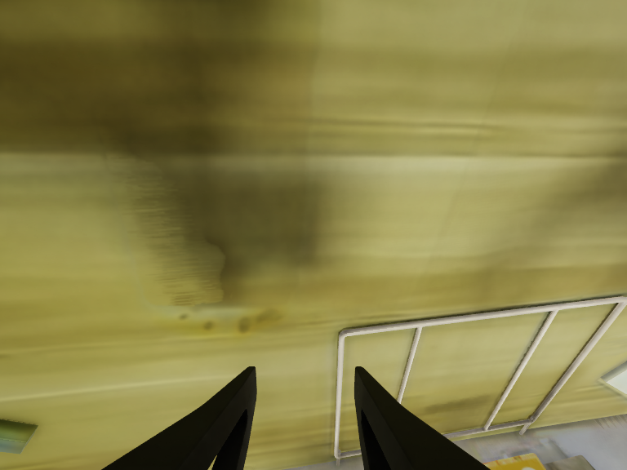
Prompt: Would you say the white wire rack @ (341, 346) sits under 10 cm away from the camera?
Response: no

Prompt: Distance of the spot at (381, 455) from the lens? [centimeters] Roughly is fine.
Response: 8 cm

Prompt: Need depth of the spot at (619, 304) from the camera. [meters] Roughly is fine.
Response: 0.23 m

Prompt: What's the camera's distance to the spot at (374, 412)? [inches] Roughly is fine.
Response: 3 in

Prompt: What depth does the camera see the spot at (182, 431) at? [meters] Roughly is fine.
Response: 0.06 m

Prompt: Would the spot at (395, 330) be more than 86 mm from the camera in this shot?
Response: yes

